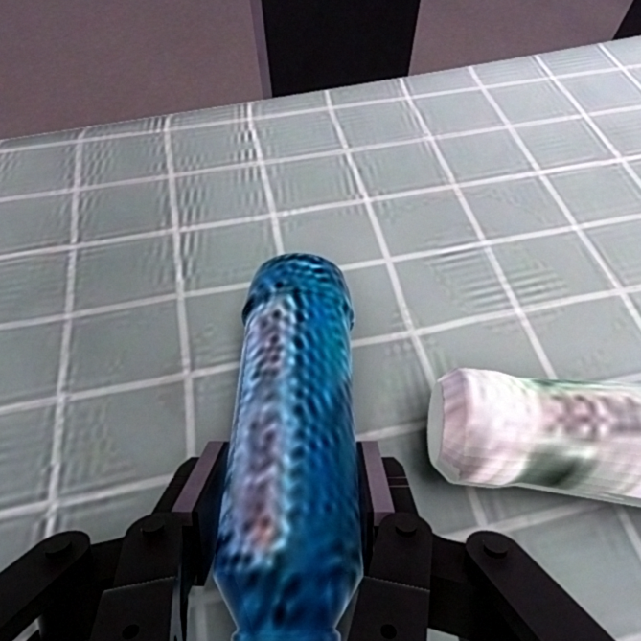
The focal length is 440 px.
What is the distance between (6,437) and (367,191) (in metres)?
0.192

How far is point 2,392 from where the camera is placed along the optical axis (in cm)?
17.5

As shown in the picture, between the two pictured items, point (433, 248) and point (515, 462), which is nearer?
point (515, 462)

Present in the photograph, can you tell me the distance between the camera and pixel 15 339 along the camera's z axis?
187 millimetres

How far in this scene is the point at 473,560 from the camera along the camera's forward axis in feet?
0.293

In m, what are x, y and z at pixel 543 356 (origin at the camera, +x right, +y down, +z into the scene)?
(0.093, 0.015, 0.180)

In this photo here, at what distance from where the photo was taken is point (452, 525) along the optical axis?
149mm

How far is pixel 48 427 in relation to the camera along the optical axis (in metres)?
0.168

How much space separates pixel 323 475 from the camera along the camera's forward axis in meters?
0.118

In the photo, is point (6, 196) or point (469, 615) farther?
point (6, 196)

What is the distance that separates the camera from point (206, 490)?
0.115 meters

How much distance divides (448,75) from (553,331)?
0.619 feet

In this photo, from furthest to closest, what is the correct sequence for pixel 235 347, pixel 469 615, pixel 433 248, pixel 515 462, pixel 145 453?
pixel 433 248 > pixel 235 347 > pixel 145 453 > pixel 515 462 > pixel 469 615

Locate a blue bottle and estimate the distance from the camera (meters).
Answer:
(297, 420), 0.124 meters

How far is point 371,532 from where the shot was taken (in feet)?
0.351

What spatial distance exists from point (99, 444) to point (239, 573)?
8.7 cm

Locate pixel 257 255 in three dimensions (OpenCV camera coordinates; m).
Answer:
(-0.030, -0.031, 0.208)
